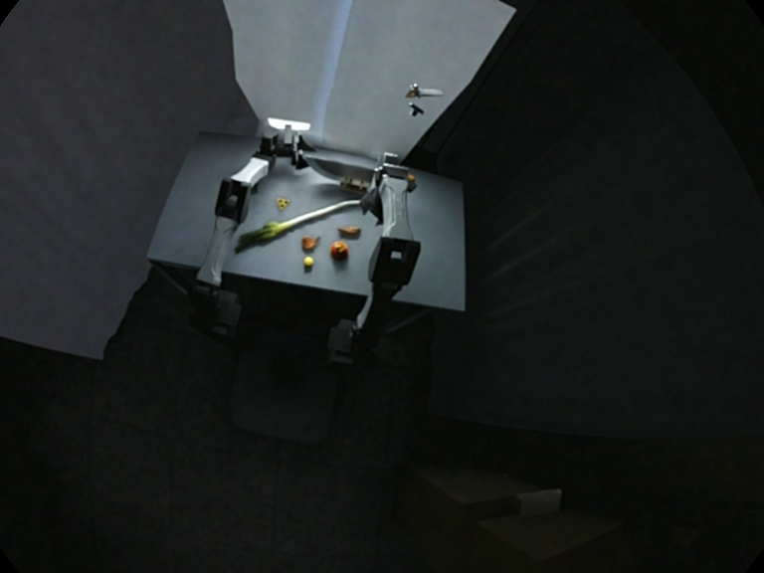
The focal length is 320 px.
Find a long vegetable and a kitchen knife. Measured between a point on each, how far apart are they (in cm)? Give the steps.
Long vegetable: pixel (245, 238), depth ≈ 100.6 cm
Kitchen knife: pixel (332, 173), depth ≈ 111.5 cm
Difference across the image ≈ 37.9 cm
Depth difference = 111.5 - 100.6 = 10.9 cm
Straight-line distance = √(difference across the image² + depth difference²) = √(37.9² + 10.9²) = 39.4 cm
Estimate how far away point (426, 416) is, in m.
1.75
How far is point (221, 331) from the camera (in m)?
0.92
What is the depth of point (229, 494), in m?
1.33
